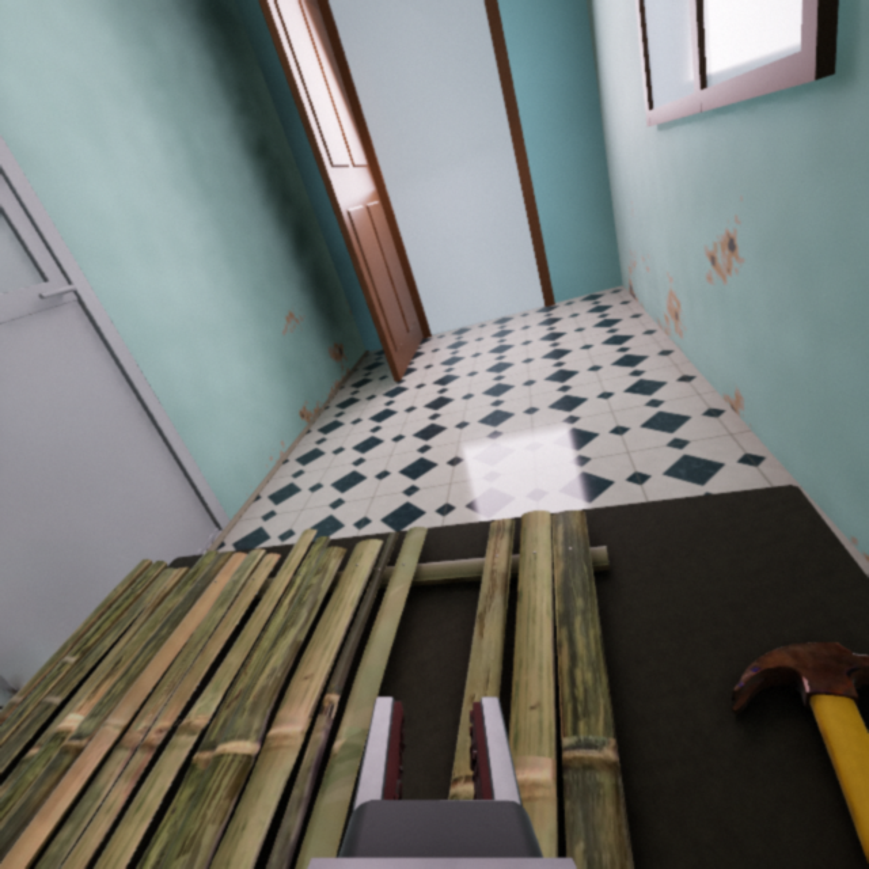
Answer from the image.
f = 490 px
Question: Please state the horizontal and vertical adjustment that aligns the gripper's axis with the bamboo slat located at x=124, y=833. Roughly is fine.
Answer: left 25 cm, then down 29 cm

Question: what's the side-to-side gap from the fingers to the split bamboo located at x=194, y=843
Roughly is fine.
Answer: left 18 cm

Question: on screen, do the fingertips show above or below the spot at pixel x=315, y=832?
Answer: above

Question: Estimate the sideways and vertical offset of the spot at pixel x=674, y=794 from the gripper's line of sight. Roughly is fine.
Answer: right 16 cm, then down 20 cm

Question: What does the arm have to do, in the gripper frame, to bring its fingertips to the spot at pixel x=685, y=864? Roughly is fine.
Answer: right 15 cm, then down 21 cm, then forward 12 cm

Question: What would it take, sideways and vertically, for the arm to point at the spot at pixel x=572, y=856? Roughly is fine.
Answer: right 8 cm, then down 21 cm

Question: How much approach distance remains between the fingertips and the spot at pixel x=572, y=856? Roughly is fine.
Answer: 13 cm

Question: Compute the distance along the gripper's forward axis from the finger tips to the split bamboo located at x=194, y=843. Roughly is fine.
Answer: 18 cm

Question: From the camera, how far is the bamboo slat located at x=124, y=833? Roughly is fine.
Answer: 40 cm

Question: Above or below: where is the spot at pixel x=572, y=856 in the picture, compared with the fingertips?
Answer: below

